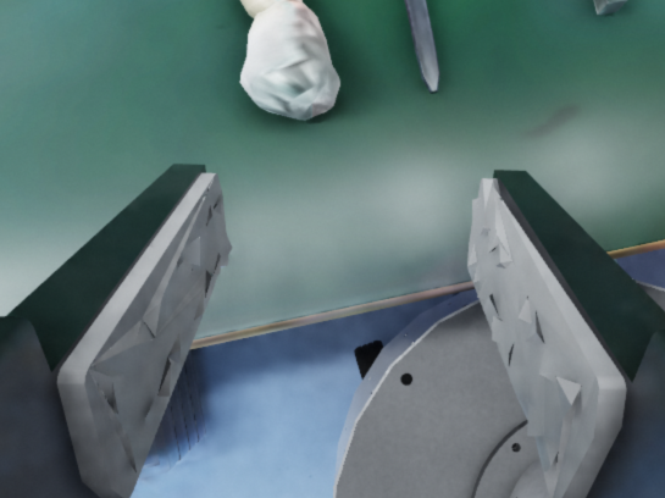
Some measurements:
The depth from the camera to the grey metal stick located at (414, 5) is 116 mm.
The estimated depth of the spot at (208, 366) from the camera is 863 mm.
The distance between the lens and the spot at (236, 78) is 120 mm.
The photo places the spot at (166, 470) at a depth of 686 mm.
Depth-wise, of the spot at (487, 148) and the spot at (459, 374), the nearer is the spot at (487, 148).
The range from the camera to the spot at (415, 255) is 114 mm.
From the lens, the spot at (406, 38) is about 119 mm away.
